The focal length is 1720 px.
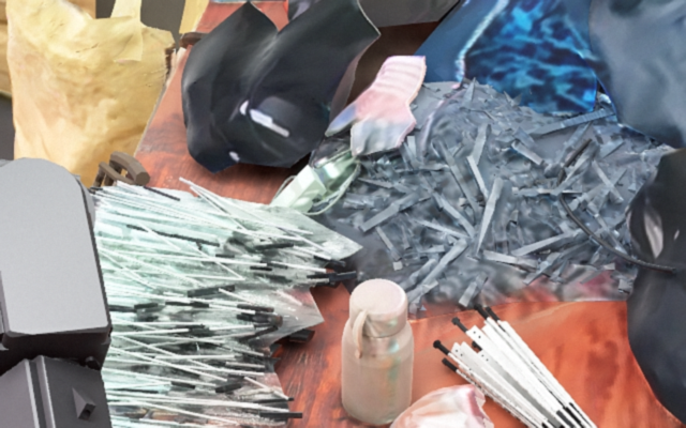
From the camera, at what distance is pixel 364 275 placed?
1.85 m

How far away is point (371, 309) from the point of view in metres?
1.63

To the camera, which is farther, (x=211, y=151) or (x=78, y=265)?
(x=211, y=151)

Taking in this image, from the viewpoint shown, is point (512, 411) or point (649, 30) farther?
point (649, 30)

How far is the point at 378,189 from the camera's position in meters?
1.93

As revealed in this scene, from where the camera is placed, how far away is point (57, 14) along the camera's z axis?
2230 mm

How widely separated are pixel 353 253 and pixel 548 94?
14.91 inches

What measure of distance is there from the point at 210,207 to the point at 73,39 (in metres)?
0.44

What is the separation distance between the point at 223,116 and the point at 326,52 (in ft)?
0.46

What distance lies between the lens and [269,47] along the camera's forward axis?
6.675 feet

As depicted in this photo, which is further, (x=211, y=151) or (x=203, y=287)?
(x=211, y=151)

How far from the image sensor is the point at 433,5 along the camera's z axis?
7.094 feet

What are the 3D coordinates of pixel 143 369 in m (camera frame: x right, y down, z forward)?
(-0.199, 0.155, 1.714)

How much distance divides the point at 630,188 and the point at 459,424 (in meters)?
0.46

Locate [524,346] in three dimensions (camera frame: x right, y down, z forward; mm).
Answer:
(182, 133, 1722)

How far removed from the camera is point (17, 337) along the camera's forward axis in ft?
4.17

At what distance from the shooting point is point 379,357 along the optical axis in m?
1.65
